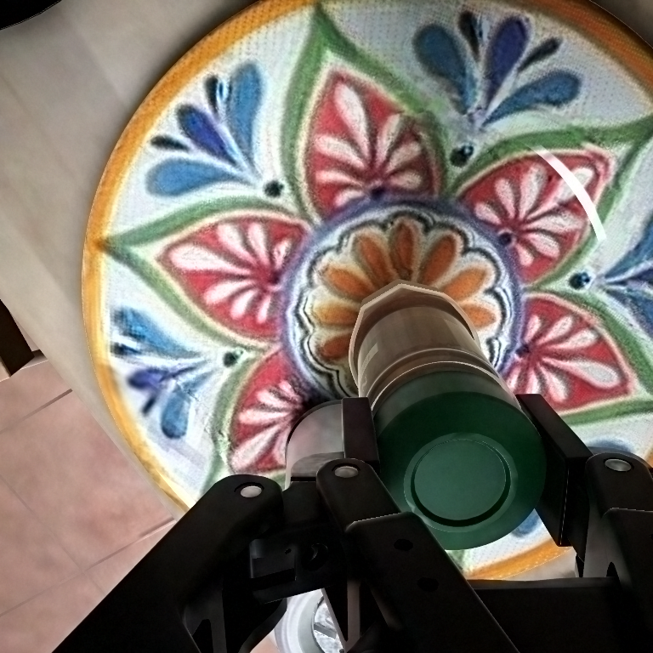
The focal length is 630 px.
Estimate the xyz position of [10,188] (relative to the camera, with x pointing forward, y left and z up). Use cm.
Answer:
(25.6, 12.8, 5.6)

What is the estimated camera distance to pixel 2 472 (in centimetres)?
134.5

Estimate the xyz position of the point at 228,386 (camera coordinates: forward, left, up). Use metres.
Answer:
(0.275, 0.043, -0.026)

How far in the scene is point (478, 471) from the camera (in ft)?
0.464

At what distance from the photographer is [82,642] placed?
0.082 m

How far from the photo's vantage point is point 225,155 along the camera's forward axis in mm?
239

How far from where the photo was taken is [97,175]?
0.835 ft

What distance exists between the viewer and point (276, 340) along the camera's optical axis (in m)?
0.271

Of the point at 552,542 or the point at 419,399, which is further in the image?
the point at 552,542

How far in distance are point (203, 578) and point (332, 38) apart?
19.3cm

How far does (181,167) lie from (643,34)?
0.595 ft

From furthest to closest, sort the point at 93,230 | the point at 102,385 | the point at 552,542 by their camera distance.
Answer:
1. the point at 552,542
2. the point at 102,385
3. the point at 93,230

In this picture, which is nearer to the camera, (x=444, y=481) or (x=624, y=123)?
(x=444, y=481)

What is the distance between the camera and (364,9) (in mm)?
222

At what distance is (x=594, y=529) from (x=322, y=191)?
17.2 centimetres

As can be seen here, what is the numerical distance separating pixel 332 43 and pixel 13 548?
149.6cm

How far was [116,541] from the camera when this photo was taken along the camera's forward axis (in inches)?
55.11

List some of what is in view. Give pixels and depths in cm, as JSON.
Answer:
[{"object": "spice shaker", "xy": [381, 343], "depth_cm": 18.8}]
